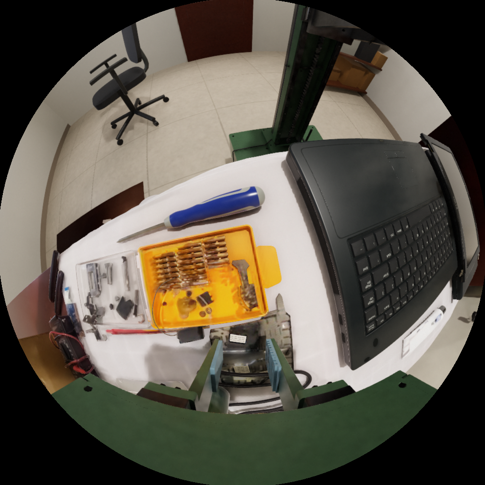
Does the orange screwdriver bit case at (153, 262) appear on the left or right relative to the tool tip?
Left
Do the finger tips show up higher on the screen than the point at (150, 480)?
Yes
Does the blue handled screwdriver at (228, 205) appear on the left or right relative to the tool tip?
Left
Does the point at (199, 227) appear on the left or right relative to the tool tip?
Left
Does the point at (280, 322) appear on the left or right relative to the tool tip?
Right
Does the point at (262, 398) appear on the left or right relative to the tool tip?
Right
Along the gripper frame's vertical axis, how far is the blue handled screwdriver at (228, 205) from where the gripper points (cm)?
Up: 13.1 centimetres
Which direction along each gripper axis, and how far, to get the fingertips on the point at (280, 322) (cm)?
Right: 3.6 centimetres / up: 1.8 centimetres / forward: 2.4 centimetres
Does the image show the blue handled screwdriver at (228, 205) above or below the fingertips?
Above
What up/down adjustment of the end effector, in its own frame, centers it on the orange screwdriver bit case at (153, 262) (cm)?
Up: 7.9 centimetres
